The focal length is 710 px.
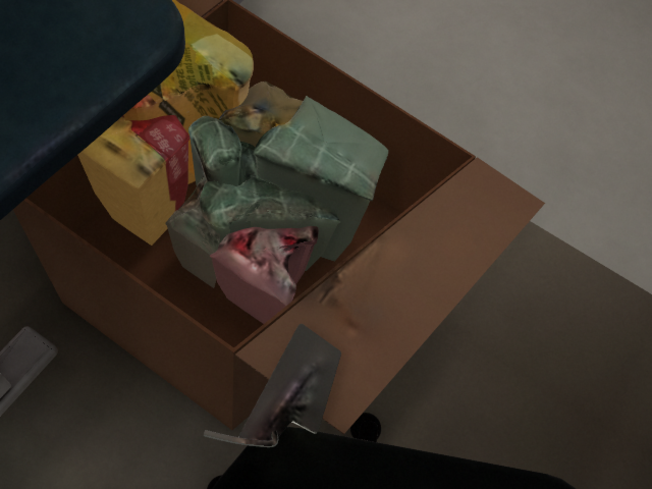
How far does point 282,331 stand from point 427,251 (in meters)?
0.220

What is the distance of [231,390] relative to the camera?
981 mm

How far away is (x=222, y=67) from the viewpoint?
0.979 meters

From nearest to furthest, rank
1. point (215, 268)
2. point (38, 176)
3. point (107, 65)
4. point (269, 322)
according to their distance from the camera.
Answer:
point (38, 176), point (107, 65), point (269, 322), point (215, 268)

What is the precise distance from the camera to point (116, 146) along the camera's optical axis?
0.954 meters

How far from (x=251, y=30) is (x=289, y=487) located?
2.286 ft

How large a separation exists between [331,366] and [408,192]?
1.472 ft

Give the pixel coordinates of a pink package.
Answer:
[263, 272]

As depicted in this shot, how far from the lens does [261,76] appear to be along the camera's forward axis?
1183 mm

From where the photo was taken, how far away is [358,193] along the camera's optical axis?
0.948 metres

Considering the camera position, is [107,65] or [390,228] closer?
[107,65]

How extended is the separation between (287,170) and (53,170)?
1.397ft

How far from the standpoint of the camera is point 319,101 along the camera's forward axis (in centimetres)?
113.4

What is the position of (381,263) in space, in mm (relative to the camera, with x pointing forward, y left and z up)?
(913, -71, -24)

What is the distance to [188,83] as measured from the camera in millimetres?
966

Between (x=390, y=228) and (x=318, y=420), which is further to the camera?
(x=390, y=228)

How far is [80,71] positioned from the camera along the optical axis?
1.930ft

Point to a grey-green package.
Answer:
[182,223]

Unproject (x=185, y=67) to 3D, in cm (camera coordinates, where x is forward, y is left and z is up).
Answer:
(96.9, 19.0, 24.0)
